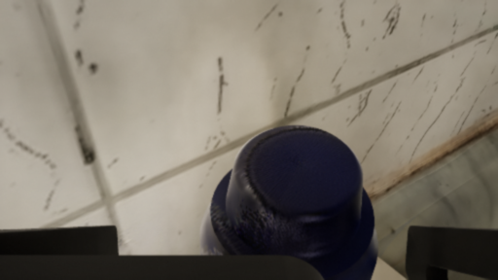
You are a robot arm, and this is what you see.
Exercise: find the lateral displacement from the fingertips to the surface at (466, 213).
Right: 19.6 cm
Is the tool tip left of the surface at (396, 272)? Write 1 for yes and 0 for no.
1
Along the direction of approach, how far does the surface at (396, 272) lie ahead of the tips?
19.3 cm
Is 20 cm more than the distance from the fingertips to the surface at (441, 220)? Write 1 for yes and 0 for no.
0
